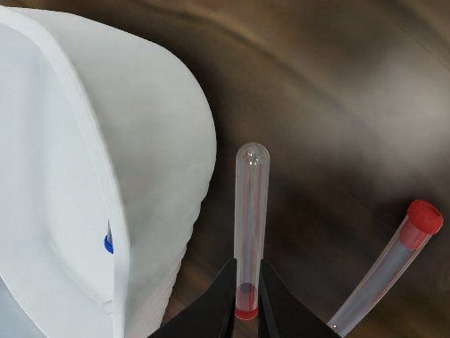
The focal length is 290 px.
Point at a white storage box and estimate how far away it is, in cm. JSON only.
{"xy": [114, 145], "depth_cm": 5.6}
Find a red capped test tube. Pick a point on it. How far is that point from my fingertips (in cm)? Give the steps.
Where the fingertips would meet: at (248, 269), depth ≈ 11.7 cm
Red capped test tube: at (247, 263), depth ≈ 10.9 cm
Forward = object depth - fingertip depth = 10.9 - 11.7 = -0.8 cm
Right of the fingertips ≈ 0.0 cm
Down from the fingertips ≈ -0.5 cm
Total distance = √(forward² + right² + down²) = √((-0.8)² + 0.0² + (-0.5)²) = 0.9 cm
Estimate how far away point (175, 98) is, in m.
0.080
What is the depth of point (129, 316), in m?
0.096
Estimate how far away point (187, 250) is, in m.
0.150
